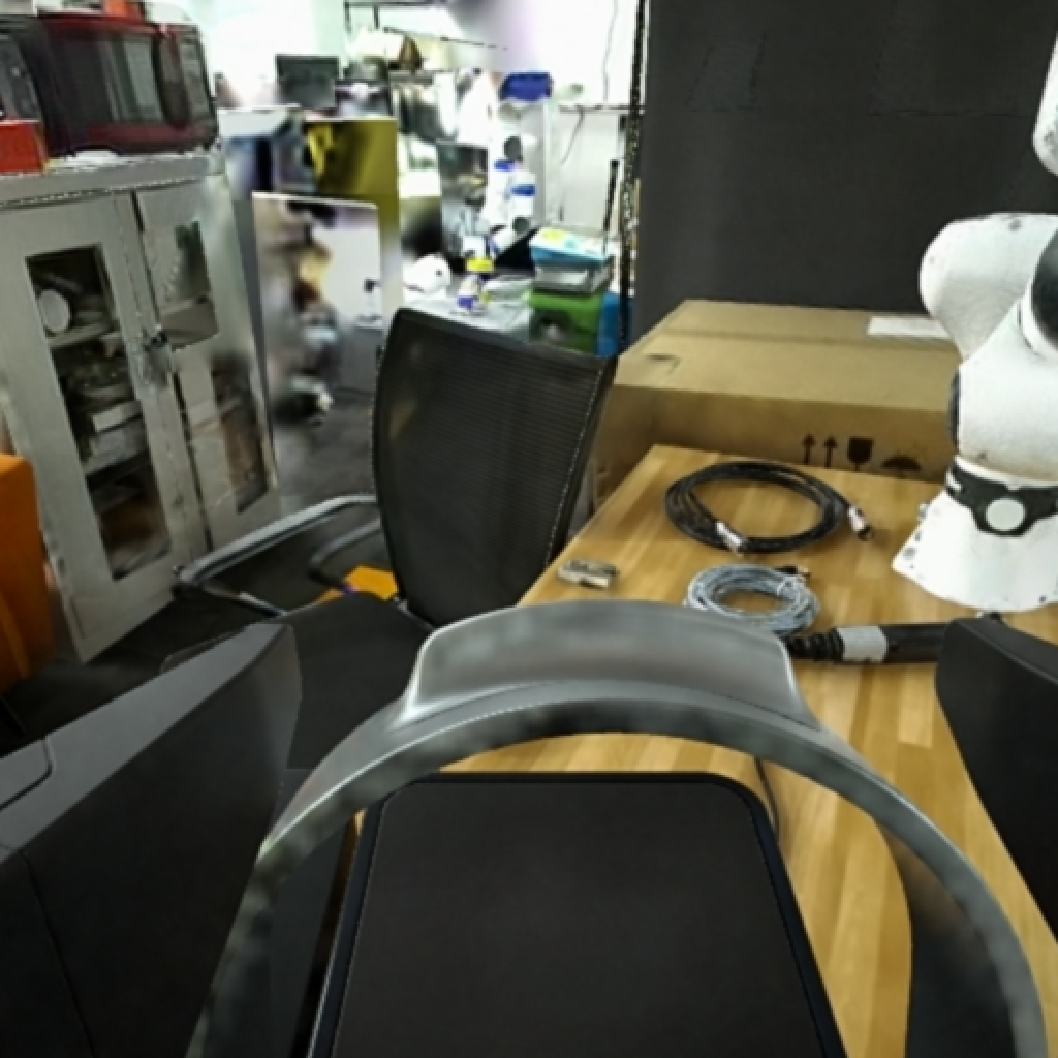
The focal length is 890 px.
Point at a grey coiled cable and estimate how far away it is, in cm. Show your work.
Position in the image: (720, 575)
Edge pixels: (688, 598), (817, 603)
Span in pixels = √((817 - 688)² + (603 - 598)²) = 129 px
Actual span ≈ 13.9 cm
Distance = focal length × actual span / span in pixels = 890 × 13.9 / 129 = 95.9 cm
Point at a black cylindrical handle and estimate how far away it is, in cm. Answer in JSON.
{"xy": [852, 649], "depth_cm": 85.3}
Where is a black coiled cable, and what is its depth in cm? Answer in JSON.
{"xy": [732, 538], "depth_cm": 106.4}
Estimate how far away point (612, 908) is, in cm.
23.1
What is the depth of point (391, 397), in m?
1.38
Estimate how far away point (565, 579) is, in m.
1.02
